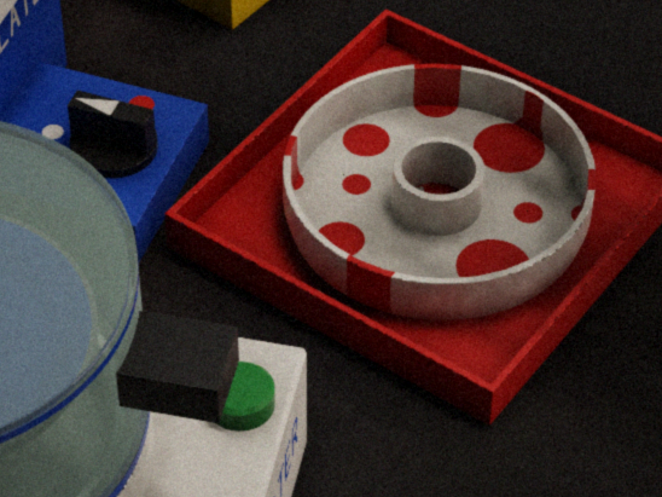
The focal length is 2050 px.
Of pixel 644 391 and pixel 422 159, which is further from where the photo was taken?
pixel 422 159

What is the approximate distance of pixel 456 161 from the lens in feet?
2.766

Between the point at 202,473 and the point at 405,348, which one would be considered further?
the point at 405,348

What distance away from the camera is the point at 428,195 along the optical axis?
817 millimetres

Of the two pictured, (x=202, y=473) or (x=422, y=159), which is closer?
(x=202, y=473)

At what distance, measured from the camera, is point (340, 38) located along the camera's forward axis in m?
0.925

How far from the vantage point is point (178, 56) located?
3.005ft

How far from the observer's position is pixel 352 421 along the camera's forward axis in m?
0.775

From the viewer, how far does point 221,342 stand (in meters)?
0.624

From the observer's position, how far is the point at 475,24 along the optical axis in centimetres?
93.2

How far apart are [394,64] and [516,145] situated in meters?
0.074

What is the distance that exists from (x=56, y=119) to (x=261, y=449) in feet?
0.722

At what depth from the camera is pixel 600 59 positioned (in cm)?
91.6

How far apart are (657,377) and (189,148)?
0.215 metres

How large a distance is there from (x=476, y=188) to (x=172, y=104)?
136 mm

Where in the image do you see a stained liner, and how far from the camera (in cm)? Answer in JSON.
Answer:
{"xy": [501, 125], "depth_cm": 87.5}

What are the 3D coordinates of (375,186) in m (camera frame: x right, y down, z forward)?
(0.018, -0.025, 0.849)

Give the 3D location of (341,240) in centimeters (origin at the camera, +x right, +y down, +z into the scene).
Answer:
(0.4, -0.3, 82.8)
